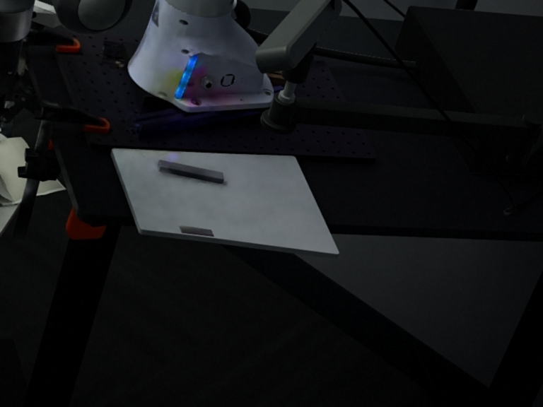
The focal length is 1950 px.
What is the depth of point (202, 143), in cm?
287.8
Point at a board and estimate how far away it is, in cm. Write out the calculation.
Location: (168, 196)
Opposite edges: (121, 183), (318, 208)
Size in the image = sqrt((318 - 121)**2 + (208 - 183)**2) = 199 px
True size ~ 29.3 cm
Depth = focal length * true size / size in the image = 1950 * 29.3 / 199 = 287.1 cm
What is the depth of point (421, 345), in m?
3.944
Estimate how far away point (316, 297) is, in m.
4.069
